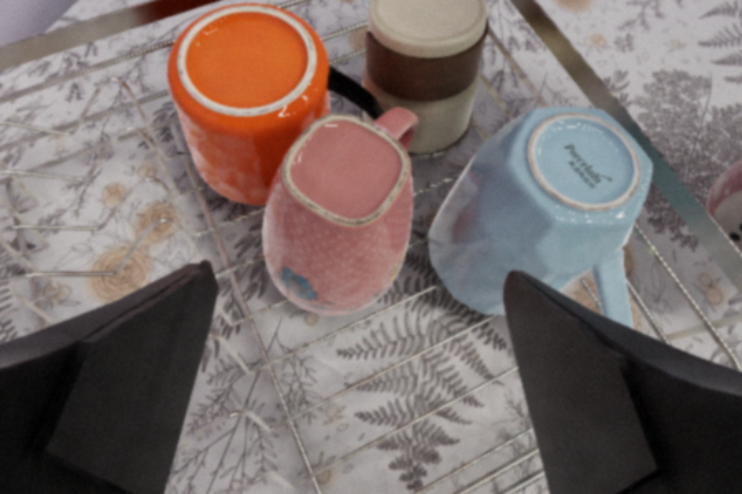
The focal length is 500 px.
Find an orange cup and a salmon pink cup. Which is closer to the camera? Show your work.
Orange cup: at (257, 100), depth ≈ 24.6 cm
Salmon pink cup: at (357, 232), depth ≈ 20.0 cm
Comparison: 20.0 < 24.6
Closer: salmon pink cup
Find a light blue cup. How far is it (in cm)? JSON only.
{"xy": [587, 176], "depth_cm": 20.4}
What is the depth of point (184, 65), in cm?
24.7
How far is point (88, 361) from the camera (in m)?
0.09
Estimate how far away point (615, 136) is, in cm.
21.0
